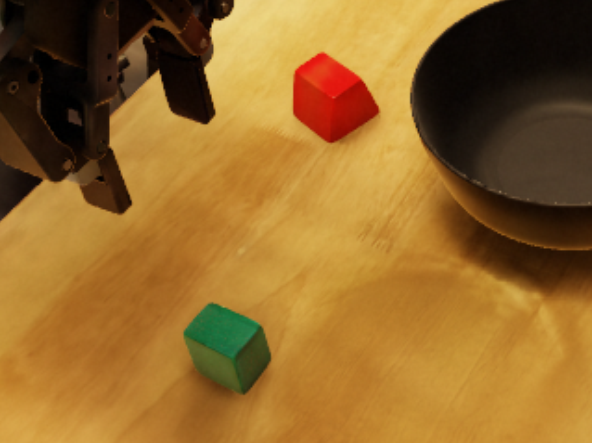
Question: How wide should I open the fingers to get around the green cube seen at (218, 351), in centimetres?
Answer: 4.7 cm

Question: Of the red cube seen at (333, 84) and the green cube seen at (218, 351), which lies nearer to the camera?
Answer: the green cube

